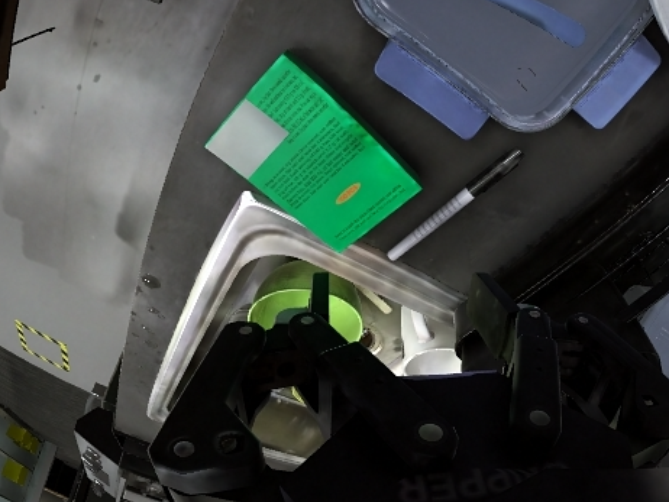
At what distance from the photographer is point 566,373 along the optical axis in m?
0.113

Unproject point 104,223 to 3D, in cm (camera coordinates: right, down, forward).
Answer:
(-97.7, -12.3, 140.4)

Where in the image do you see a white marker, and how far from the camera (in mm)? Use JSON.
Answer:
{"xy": [436, 220], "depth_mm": 281}

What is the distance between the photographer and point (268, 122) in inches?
8.81

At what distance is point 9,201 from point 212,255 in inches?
70.01

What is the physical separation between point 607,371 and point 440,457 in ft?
0.243

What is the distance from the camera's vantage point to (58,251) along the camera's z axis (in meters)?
1.523

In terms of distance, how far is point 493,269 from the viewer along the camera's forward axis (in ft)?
1.068

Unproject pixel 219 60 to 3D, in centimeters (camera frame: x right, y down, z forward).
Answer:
(-7.4, -12.5, 21.7)

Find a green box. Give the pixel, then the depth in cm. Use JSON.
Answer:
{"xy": [309, 177], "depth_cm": 24.8}

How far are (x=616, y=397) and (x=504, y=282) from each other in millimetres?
211

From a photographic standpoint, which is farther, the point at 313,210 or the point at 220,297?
the point at 220,297

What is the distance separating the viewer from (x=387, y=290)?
0.345m

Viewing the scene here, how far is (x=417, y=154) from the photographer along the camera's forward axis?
0.846ft

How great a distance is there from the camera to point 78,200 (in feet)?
4.354

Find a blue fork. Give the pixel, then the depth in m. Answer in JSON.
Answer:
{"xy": [549, 16], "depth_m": 0.175}

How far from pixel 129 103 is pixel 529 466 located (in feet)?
4.435

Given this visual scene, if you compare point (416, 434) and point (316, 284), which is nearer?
point (416, 434)

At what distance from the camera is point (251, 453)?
66 mm
